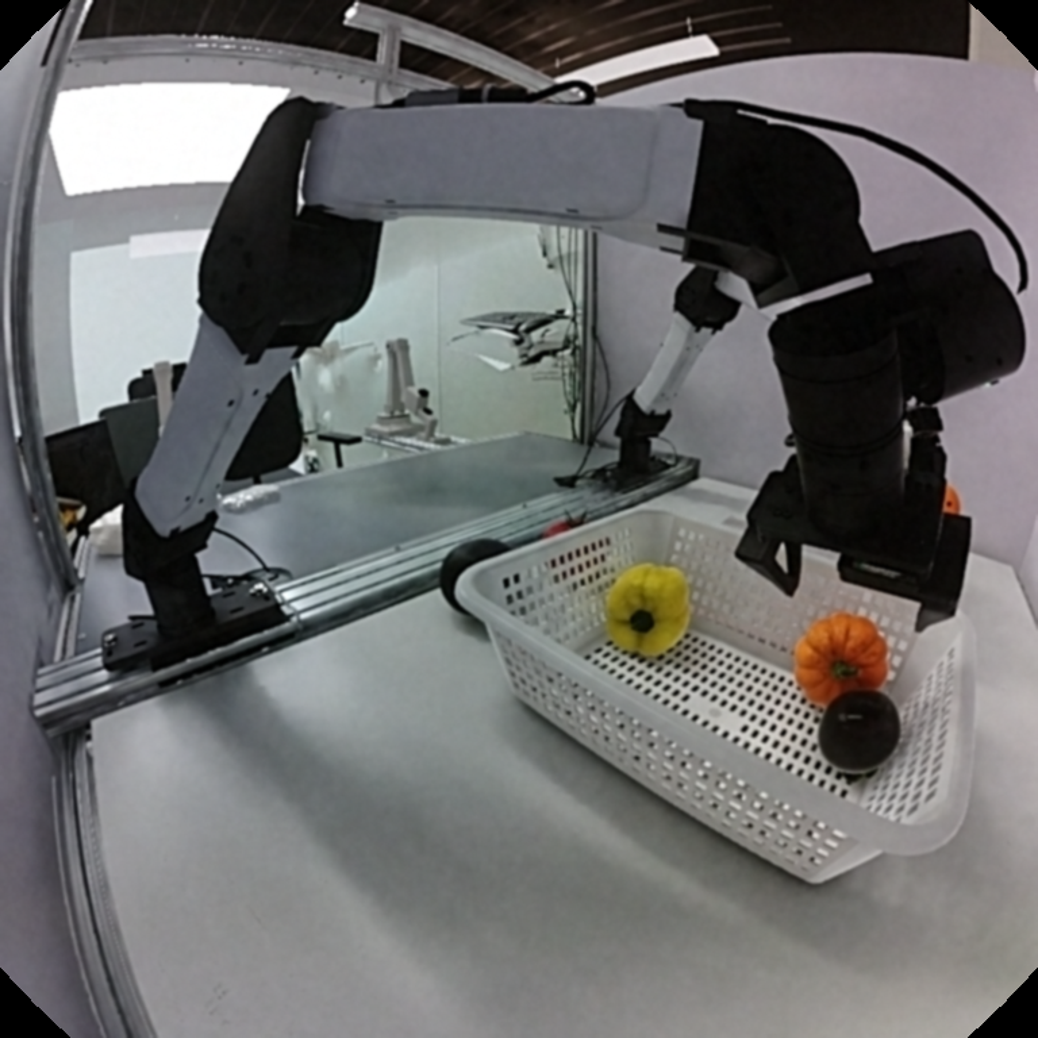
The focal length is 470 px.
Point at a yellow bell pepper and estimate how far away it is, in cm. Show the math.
Location: (652, 615)
Edges: (648, 563), (648, 655)
Apparent span = 655 − 563 = 92 px
True span ≈ 8.2 cm
Depth = focal length × true span / apparent span = 470 × 8.2 / 92 = 41.9 cm
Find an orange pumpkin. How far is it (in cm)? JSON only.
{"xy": [841, 665], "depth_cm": 28.4}
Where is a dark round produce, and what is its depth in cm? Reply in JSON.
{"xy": [854, 722], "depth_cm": 23.4}
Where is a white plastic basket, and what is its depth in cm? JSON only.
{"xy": [930, 827], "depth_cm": 11.0}
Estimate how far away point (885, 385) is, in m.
0.14
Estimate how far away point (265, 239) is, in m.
0.17
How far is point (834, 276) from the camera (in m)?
0.12
